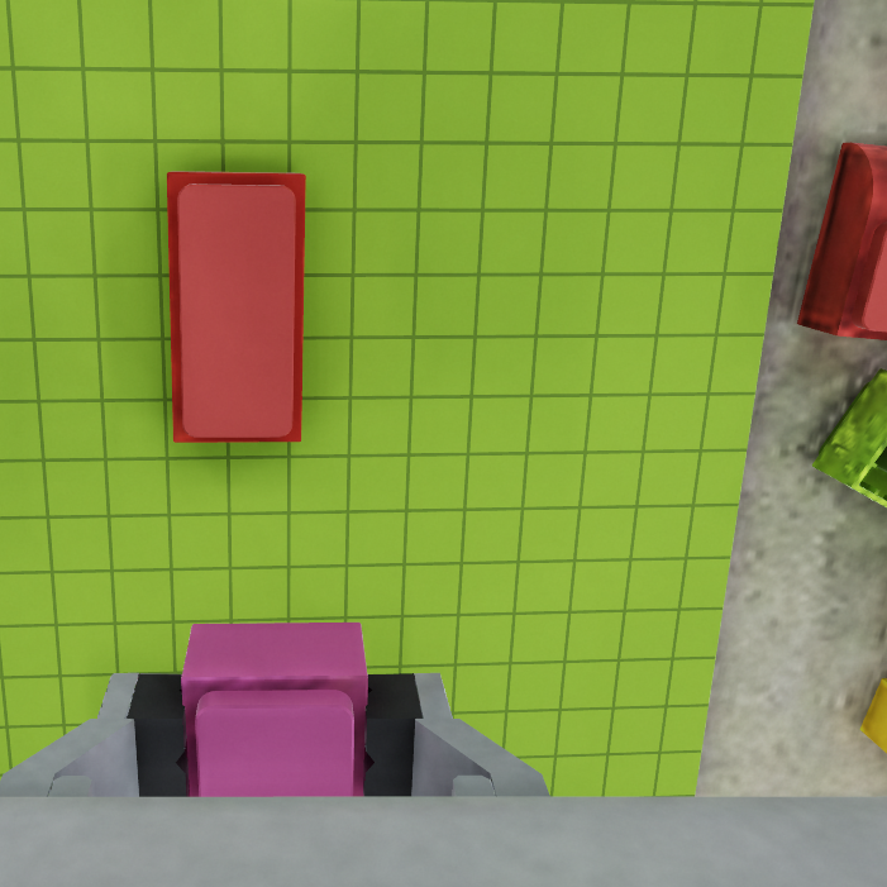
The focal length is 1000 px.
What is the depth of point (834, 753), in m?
0.321
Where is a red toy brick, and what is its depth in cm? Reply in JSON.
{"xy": [214, 396], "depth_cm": 23.8}
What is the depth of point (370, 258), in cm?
25.3
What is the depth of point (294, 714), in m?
0.166
